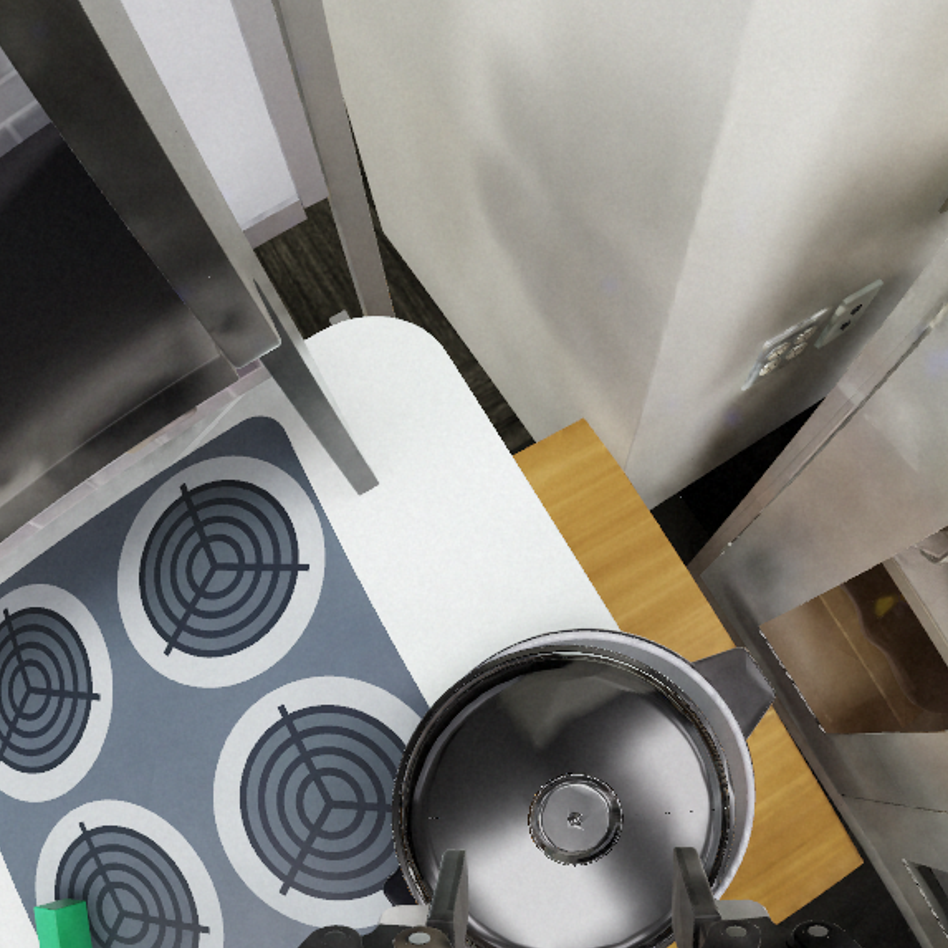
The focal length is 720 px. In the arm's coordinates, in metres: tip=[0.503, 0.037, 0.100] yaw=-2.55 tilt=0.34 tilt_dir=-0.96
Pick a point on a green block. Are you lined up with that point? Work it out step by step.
Green block: at (58, 937)
Where the gripper would land: (569, 861)
Error right in the picture ≈ -0.243 m
Error up in the picture ≈ -0.073 m
Picture right, in the arm's axes = (cos(yaw), sin(yaw)) = (cos(-2.55), sin(-2.55)) = (-0.830, -0.558)
Picture up, in the arm's axes = (-sin(yaw), cos(yaw)) = (0.558, -0.830)
Move = error right · picture right + error up · picture up = -0.243 · (-0.830, -0.558) + (-0.073) · (0.558, -0.830) = (0.161, 0.196) m
New position = tip + move = (0.503, 0.037) + (0.161, 0.196) = (0.664, 0.233) m
Distance to move = √(0.161² + 0.196²) = 0.254 m
Lined up (within 0.02 m)? 0.254 ≥ 0.02, so no
